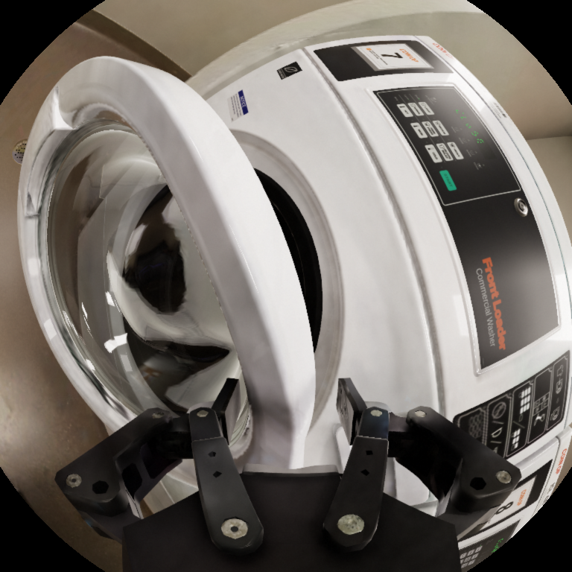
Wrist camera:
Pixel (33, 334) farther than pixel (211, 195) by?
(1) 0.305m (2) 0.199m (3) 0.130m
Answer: 1
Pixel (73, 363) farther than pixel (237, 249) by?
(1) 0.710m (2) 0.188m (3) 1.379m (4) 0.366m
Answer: 2
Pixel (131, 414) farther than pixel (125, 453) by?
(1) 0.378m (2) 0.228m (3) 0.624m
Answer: 2
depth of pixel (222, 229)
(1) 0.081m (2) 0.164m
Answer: 1
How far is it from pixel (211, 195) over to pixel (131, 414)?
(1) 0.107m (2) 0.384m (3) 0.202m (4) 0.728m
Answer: 2
